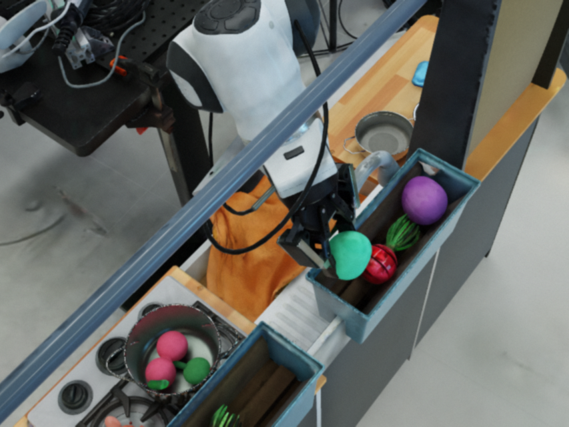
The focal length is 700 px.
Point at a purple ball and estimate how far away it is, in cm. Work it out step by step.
Location: (419, 206)
Opposite edges: (406, 184), (440, 217)
Apparent span = sqrt((440 - 406)^2 + (217 - 184)^2) = 47 px
Physical span ≈ 6.4 cm
Depth = focal length * physical span / apparent span = 700 * 6.4 / 47 = 95.3 cm
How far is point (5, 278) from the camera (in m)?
1.83
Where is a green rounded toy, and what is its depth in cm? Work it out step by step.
Location: (352, 248)
Opposite edges: (346, 231), (358, 276)
Apparent span = sqrt((358 - 346)^2 + (276 - 231)^2) = 47 px
Physical span ≈ 5.7 cm
Depth = focal length * physical span / apparent span = 700 * 5.7 / 47 = 84.9 cm
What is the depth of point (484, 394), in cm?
152.4
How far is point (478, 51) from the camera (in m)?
0.84
